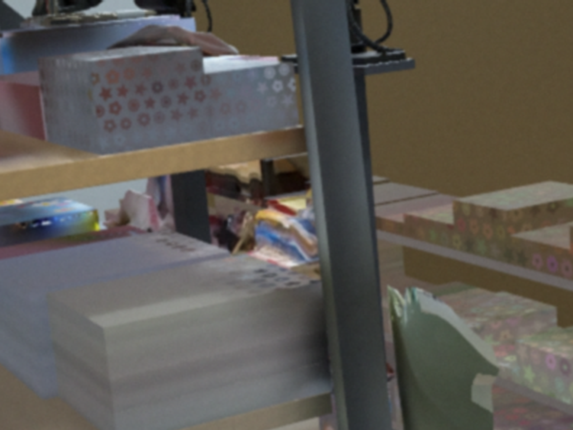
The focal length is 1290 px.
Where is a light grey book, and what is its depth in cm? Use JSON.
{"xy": [248, 284], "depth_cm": 118.4}
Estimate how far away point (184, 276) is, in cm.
123.6
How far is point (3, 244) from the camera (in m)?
1.71
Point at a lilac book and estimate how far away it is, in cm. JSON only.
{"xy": [142, 250], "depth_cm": 135.0}
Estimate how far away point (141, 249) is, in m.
1.36
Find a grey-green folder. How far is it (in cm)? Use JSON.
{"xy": [464, 374], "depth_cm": 97.5}
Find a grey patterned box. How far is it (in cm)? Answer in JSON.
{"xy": [102, 112], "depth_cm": 105.5}
